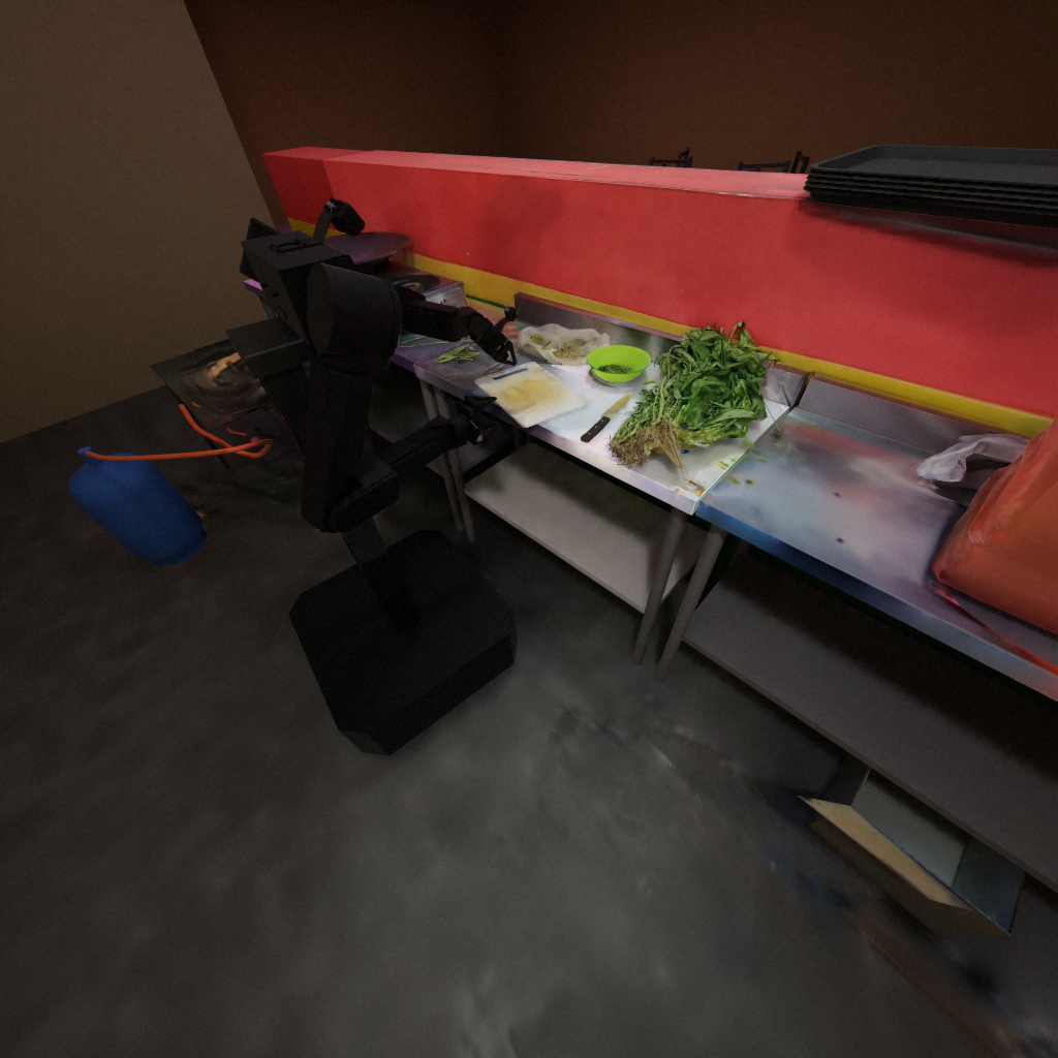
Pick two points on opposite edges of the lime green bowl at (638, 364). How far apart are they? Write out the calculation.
Actual size ~ 17.4 cm
Edges: (588, 364), (649, 364)
Size in the image = 649 - 588 = 61 px
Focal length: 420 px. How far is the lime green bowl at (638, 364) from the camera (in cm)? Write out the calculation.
Distance from the camera = focal length * actual size / size in the image = 420 * 17.4 / 61 = 119.8 cm
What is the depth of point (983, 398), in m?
0.862
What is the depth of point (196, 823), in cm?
125.5
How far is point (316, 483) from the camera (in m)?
0.778
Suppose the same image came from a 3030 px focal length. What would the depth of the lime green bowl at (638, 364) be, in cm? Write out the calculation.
Distance from the camera = focal length * actual size / size in the image = 3030 * 17.4 / 61 = 864.3 cm
